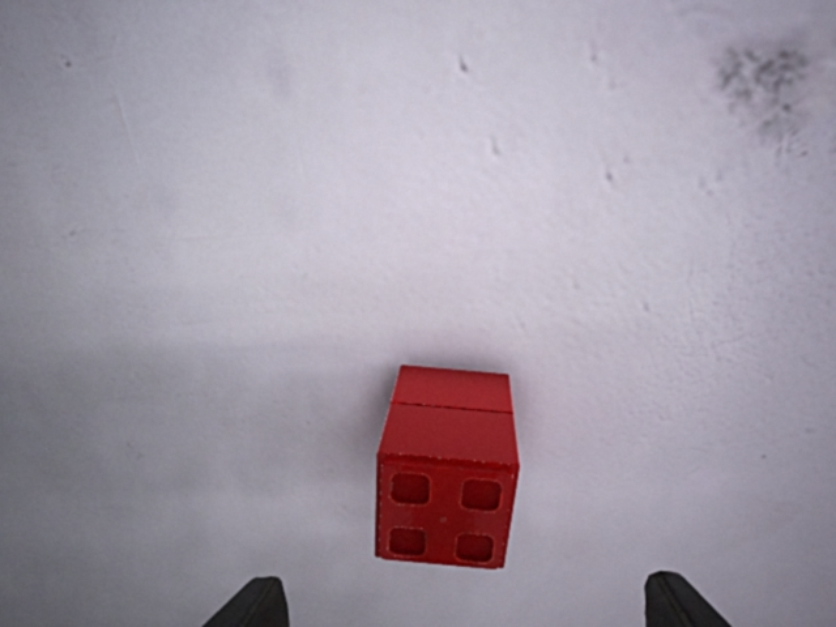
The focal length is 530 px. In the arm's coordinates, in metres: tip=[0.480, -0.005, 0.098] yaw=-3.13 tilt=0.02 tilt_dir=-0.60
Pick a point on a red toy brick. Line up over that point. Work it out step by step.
Red toy brick: pixel (438, 383)
Where the gripper would land: (465, 493)
Gap right in the image ≈ -0.007 m
Gap up in the image ≈ 0.011 m
Image right, in the arm's axes = (cos(yaw), sin(yaw)) = (cos(-3.13), sin(-3.13)) = (-1.000, -0.012)
Image up, in the arm's axes = (-sin(yaw), cos(yaw)) = (0.012, -1.000)
Move = gap right × image right + gap up × image up = -0.007 × (-1.000, -0.012) + 0.011 × (0.012, -1.000) = (0.007, -0.011) m
Goal = tip + move = (0.480, -0.005) + (0.007, -0.011) = (0.487, -0.016) m
Distance to move = √(0.007² + (-0.011)²) = 0.013 m
Lined up before the move (within 0.02 m)? 0.013 < 0.02, so yes
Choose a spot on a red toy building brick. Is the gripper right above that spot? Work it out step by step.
Red toy building brick: pixel (455, 516)
Where the gripper would land: (465, 493)
Gap right in the image ≈ -0.002 m
Gap up in the image ≈ -0.005 m
Image right, in the arm's axes = (cos(yaw), sin(yaw)) = (cos(-3.13), sin(-3.13)) = (-1.000, -0.012)
Image up, in the arm's axes = (-sin(yaw), cos(yaw)) = (0.012, -1.000)
Move = gap right × image right + gap up × image up = -0.002 × (-1.000, -0.012) + (-0.005) × (0.012, -1.000) = (0.002, 0.005) m
Goal = tip + move = (0.480, -0.005) + (0.002, 0.005) = (0.482, 0.000) m
Distance to move = √(0.002² + 0.005²) = 0.005 m
Lined up (within 0.02 m)? 0.005 < 0.02, so yes
